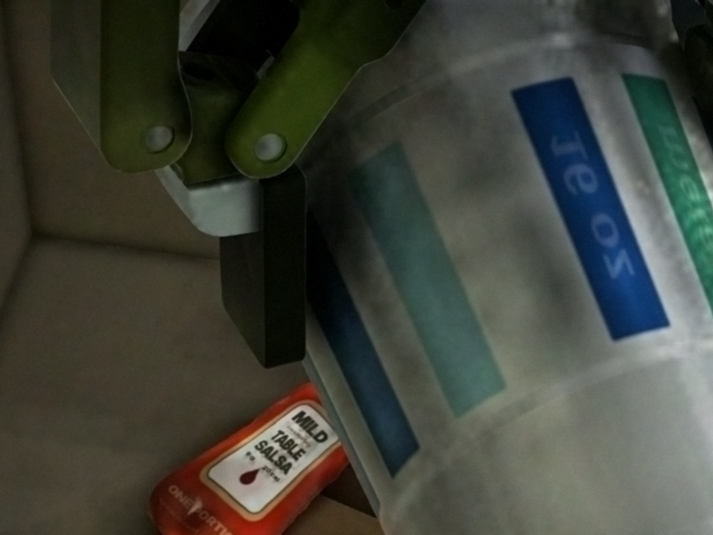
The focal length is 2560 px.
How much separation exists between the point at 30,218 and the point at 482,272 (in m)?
0.314

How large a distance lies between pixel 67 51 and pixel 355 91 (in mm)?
52

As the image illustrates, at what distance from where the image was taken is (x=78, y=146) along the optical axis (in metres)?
0.671

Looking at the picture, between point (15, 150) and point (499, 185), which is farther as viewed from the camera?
point (15, 150)

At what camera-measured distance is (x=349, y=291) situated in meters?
0.414

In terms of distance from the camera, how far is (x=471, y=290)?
1.312 feet

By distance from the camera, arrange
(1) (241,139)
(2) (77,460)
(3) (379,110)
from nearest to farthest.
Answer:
1. (1) (241,139)
2. (3) (379,110)
3. (2) (77,460)

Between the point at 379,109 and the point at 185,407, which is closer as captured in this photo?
the point at 379,109

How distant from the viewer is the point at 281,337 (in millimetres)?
415

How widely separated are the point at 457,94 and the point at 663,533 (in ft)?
0.258

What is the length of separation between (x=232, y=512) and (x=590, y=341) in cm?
23.0

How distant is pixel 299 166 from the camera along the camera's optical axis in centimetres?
42.1

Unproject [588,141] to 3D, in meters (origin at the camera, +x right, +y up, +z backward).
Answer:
(0.037, 0.020, -0.407)

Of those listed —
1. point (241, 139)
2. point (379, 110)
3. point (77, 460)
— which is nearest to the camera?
point (241, 139)

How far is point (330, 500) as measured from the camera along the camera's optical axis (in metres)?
0.616

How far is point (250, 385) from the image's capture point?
66.1 cm

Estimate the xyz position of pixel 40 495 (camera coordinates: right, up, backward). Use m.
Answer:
(-0.079, -0.057, -0.637)

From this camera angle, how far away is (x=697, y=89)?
44.1cm

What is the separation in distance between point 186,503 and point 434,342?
0.729 feet

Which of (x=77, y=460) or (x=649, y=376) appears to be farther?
(x=77, y=460)

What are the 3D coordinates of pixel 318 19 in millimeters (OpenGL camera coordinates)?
(-6, 37, -382)

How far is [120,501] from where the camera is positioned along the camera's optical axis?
2.085 feet
